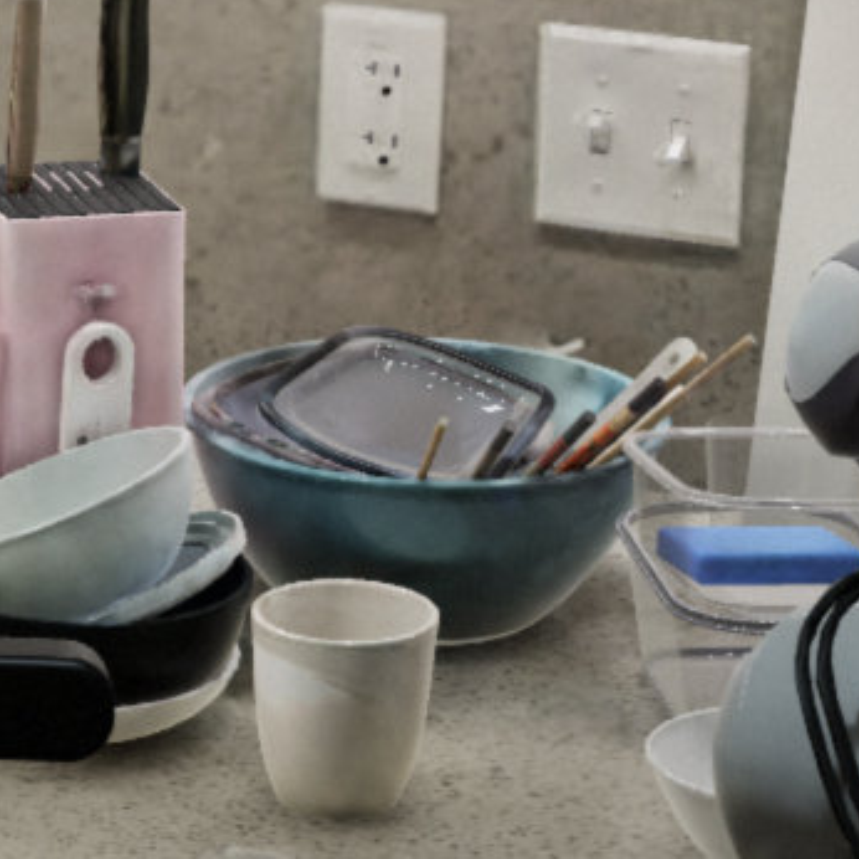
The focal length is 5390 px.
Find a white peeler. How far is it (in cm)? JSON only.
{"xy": [78, 428], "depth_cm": 277.0}
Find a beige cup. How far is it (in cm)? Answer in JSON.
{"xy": [333, 683], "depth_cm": 255.5}
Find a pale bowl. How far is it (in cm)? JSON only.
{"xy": [38, 552], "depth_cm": 262.3}
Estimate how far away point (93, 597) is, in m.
2.644
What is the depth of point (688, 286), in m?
3.052
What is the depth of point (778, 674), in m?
1.746
